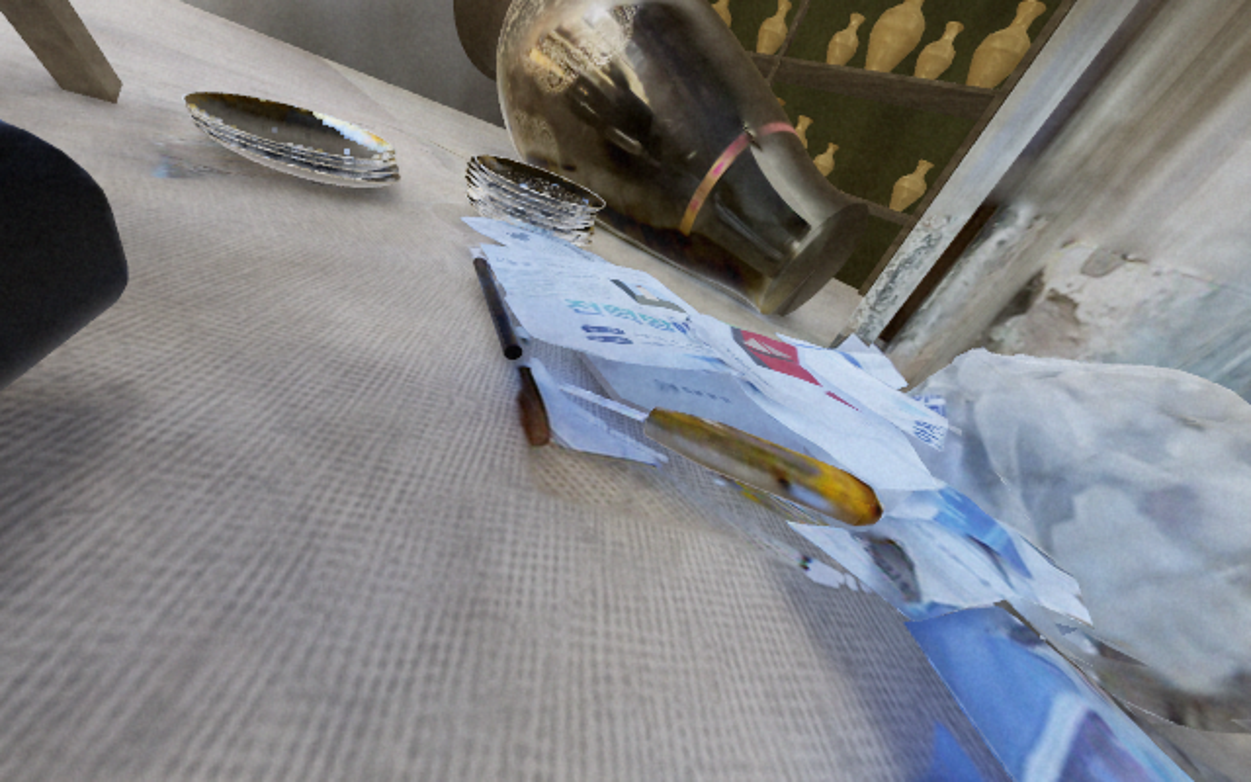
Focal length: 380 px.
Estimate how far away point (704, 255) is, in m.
0.825
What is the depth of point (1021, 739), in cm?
15.1
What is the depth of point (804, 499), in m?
0.227
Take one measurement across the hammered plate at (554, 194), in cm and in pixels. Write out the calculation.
Physical span: about 20.6 cm
Opposite edges: (477, 162), (605, 205)
Apparent span = sqrt((605 - 477)^2 + (205 - 162)^2) = 135 px
